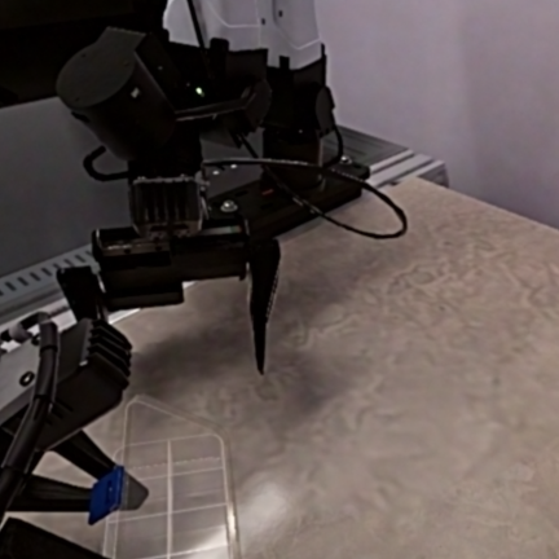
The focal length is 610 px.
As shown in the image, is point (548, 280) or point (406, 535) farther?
point (548, 280)

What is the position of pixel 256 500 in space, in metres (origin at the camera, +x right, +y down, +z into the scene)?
(-0.013, 0.130, 0.364)

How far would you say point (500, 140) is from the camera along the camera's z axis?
0.71 m

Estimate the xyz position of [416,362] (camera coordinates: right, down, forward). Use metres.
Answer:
(0.105, 0.064, 0.460)

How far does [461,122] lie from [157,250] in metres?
0.49

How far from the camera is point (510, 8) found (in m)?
0.64

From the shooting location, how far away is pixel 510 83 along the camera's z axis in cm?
67.7

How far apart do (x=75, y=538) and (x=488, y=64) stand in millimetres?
632

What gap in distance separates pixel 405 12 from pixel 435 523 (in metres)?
0.62

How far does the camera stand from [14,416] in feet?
0.77

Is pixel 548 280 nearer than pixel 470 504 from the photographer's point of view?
No

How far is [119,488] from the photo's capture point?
29.6cm

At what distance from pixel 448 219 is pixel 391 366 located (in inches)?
10.03

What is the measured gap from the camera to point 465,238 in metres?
0.62

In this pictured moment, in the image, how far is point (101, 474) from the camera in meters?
0.32

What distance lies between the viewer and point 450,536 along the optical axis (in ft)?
1.12

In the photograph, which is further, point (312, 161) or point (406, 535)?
point (312, 161)
